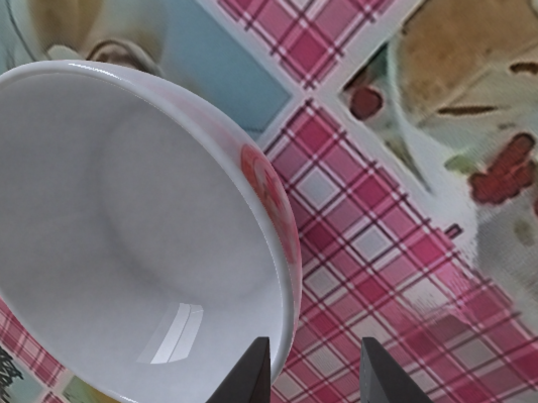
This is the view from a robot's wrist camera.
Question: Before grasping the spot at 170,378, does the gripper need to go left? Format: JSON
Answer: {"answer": true}

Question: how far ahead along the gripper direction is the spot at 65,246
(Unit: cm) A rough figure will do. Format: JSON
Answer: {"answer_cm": 7}

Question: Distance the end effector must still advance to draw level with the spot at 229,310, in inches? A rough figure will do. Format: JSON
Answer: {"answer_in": 2}

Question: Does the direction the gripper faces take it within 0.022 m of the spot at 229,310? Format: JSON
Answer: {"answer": false}

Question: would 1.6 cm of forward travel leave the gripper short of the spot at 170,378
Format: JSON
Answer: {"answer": true}

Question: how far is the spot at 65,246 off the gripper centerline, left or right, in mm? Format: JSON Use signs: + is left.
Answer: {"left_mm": 92}

